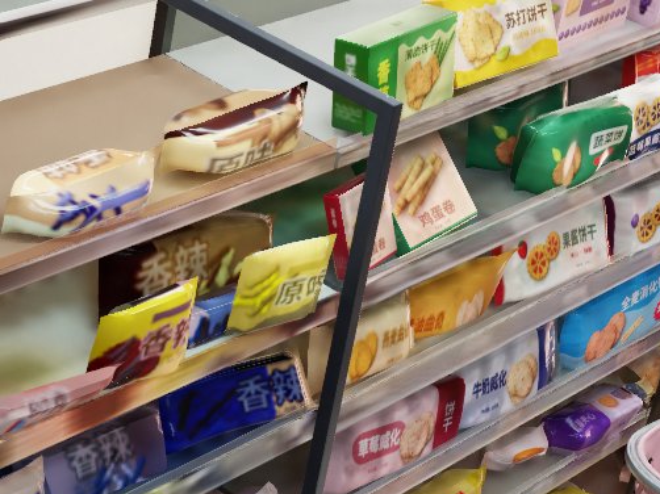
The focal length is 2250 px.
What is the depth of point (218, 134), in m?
2.384
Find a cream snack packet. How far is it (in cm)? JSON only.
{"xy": [45, 201], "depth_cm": 222.0}
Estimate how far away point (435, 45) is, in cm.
263.8
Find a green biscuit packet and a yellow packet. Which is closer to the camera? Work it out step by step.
Green biscuit packet: at (568, 139), depth ≈ 290.4 cm
Yellow packet: at (287, 269), depth ≈ 244.5 cm
Compare the depths: 244.5 < 290.4
Closer to the camera: yellow packet
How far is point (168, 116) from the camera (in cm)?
252.1
